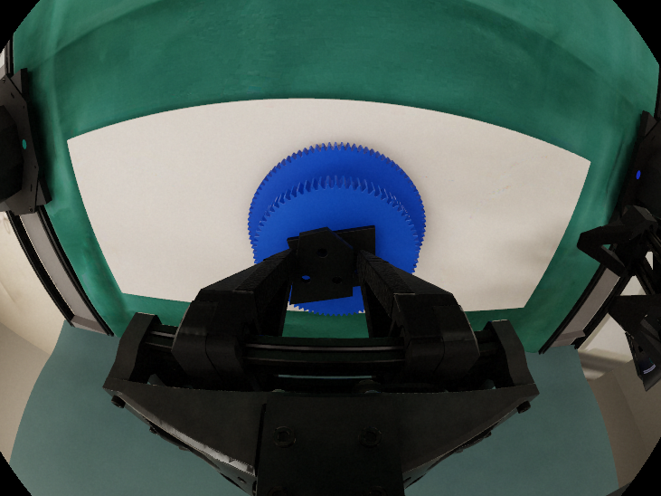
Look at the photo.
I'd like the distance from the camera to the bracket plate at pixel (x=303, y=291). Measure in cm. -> about 16.7 cm
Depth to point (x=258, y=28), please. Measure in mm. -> about 145 mm
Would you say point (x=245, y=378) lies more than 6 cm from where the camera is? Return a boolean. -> true
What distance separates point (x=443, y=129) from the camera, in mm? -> about 177 mm
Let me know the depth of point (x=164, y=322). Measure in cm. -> about 33.7 cm
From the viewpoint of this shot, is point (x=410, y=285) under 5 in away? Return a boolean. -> true
